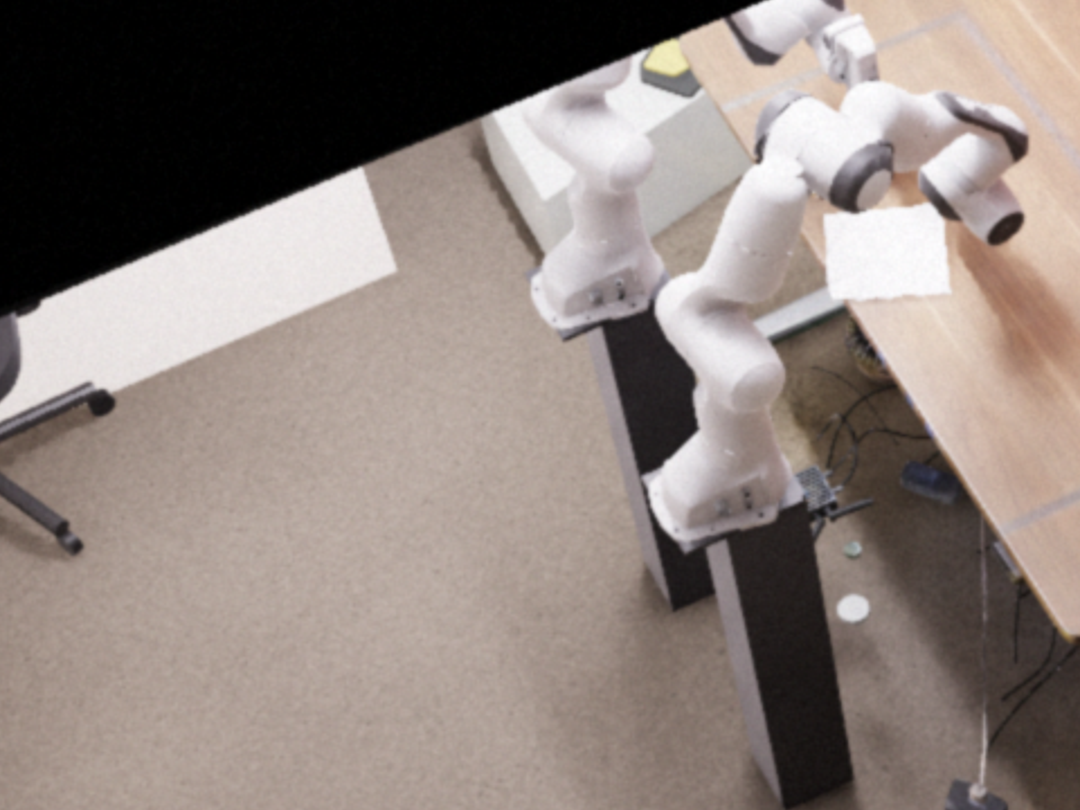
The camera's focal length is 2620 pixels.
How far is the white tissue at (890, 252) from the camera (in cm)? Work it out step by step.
Actual span ≈ 19.6 cm
Opposite edges: (825, 259), (944, 247)
Span in pixels = sqrt((944 - 825)^2 + (259 - 247)^2) = 120 px
Depth = focal length * actual span / span in pixels = 2620 * 19.6 / 120 = 427.9 cm
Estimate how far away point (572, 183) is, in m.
4.220
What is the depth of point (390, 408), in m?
5.455
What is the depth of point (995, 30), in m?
4.612
